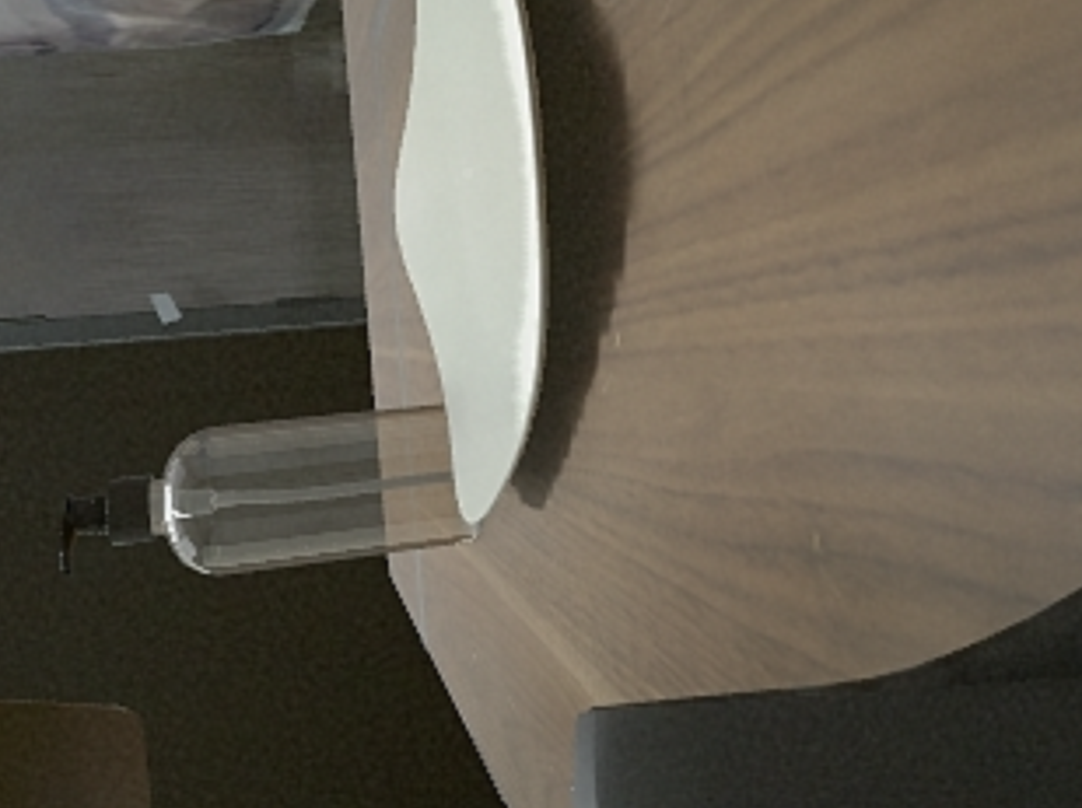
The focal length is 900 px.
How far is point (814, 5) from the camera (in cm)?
15.1
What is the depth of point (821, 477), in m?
0.160
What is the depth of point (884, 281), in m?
0.139
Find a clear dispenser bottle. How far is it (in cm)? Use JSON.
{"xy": [292, 466], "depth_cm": 41.3}
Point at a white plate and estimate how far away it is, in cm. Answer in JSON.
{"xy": [498, 204], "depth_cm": 34.4}
